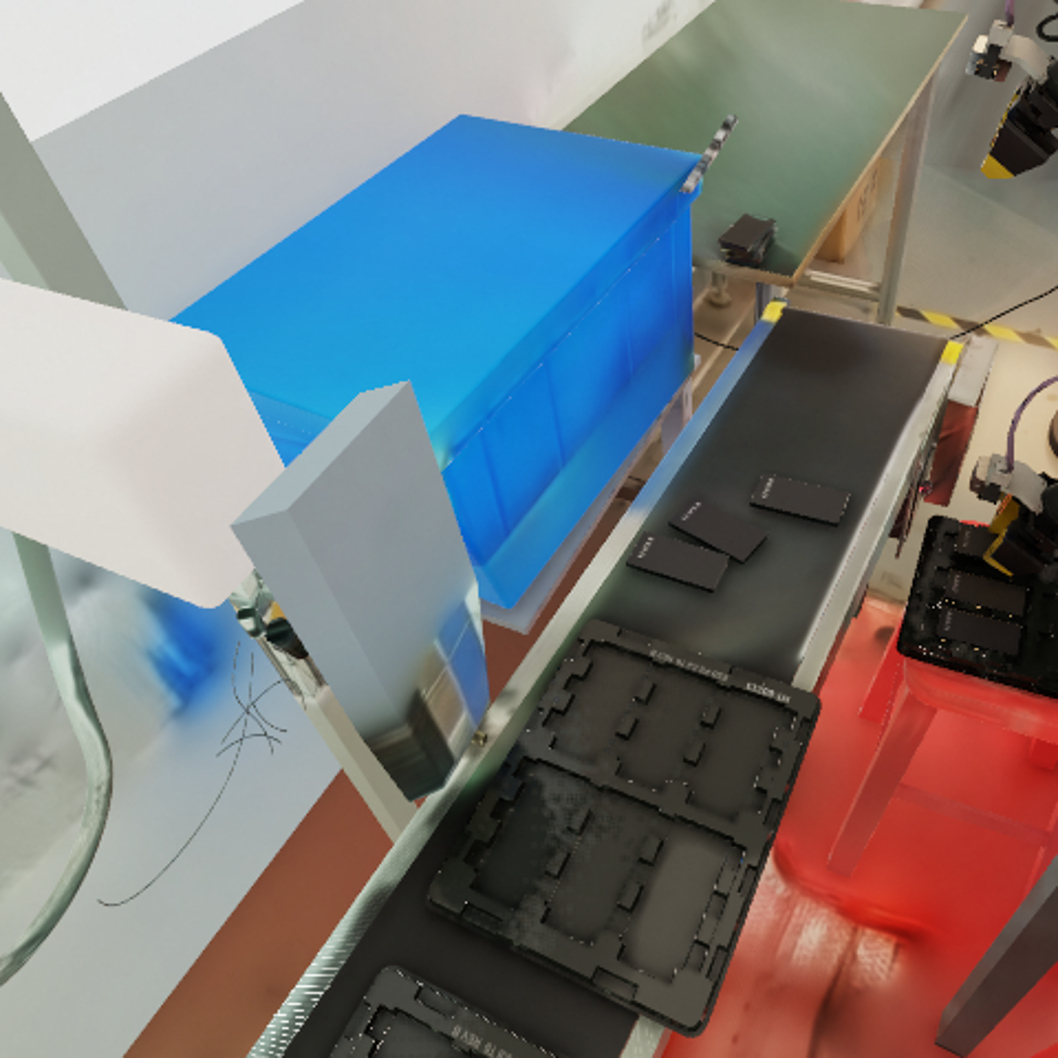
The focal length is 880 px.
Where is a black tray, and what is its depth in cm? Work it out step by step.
Location: (649, 898)
Edges: (558, 973), (716, 659)
Apparent span = √((716 - 558)² + (973 - 659)²) = 352 px
True span ≈ 27.2 cm
Distance = focal length × true span / apparent span = 880 × 27.2 / 352 = 68.0 cm
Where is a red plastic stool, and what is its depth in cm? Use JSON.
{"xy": [951, 686], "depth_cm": 99.5}
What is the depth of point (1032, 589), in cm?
104.8
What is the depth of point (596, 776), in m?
0.69
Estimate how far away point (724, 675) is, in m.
0.74
